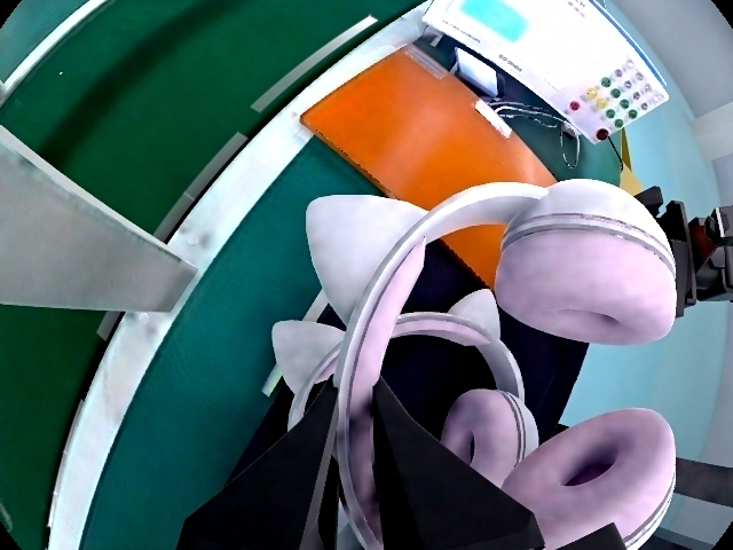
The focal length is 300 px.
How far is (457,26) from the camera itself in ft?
0.81

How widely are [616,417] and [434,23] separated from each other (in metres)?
0.39

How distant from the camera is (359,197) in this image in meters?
0.12

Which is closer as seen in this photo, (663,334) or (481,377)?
(663,334)

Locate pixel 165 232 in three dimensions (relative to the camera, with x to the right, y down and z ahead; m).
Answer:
(-0.165, -0.035, 0.210)

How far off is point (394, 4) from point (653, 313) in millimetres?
468

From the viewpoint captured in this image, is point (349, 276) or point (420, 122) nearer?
point (349, 276)

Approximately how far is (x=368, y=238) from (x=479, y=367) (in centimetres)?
21.3

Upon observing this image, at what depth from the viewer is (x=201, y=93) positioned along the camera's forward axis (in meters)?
0.23

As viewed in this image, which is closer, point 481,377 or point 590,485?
point 590,485

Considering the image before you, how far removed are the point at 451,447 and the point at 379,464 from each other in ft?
0.58

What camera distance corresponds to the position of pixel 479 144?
284mm

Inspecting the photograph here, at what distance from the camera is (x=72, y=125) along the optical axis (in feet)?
0.61

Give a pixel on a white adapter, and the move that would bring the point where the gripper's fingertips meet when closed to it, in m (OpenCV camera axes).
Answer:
(471, 73), offset (0.126, -0.275, 0.182)

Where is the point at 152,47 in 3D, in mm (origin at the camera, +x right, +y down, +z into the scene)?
(-245, -261, 217)

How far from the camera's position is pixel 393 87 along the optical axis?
10.47 inches

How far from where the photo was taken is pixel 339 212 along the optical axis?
0.369 feet

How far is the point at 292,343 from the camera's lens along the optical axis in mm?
191

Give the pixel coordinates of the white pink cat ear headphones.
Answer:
(586, 242)
